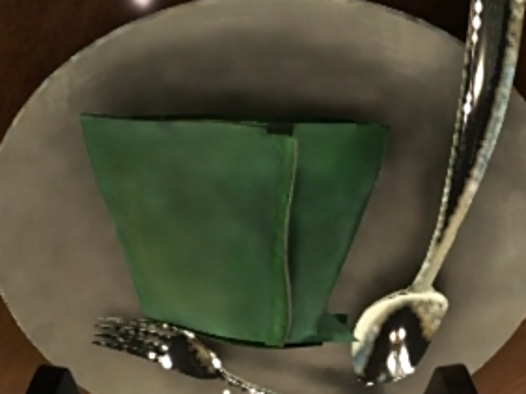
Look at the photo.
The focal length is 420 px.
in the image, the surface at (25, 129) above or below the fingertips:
above
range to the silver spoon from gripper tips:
0.10 m
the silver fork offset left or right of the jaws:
0.03 m left
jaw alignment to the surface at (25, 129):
0.07 m left and 0.05 m up
